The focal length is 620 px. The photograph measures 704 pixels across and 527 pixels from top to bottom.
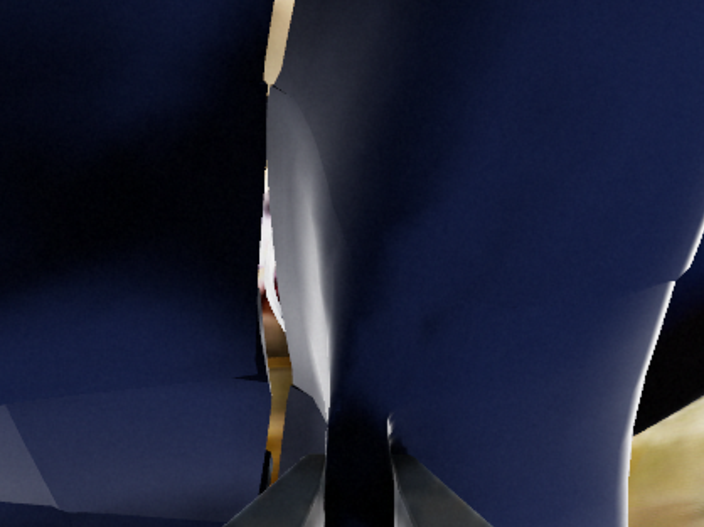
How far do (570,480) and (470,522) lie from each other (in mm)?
55

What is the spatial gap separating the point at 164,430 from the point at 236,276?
0.069 meters

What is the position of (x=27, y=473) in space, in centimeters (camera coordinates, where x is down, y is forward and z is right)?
(8.2, 21.1, -12.5)

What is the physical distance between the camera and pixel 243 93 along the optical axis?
13.9cm

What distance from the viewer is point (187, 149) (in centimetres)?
14.2

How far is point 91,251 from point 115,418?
0.235ft

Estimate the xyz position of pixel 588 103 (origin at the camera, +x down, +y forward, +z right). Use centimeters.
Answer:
(-2.0, 7.4, 3.0)

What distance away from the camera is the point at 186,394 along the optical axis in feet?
0.621

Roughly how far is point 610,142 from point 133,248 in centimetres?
11.9

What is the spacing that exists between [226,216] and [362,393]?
0.094m

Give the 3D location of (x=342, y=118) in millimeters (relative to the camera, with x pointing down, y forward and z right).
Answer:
(-25, 105, -2)

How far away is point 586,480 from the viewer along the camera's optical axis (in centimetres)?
10.1

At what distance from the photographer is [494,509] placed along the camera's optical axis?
0.096 meters

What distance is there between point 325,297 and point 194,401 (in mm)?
118

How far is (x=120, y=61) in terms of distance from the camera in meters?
0.123

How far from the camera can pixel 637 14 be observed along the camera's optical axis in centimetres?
7.0

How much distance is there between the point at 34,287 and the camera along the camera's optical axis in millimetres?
144

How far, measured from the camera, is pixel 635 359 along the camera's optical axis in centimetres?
9.1
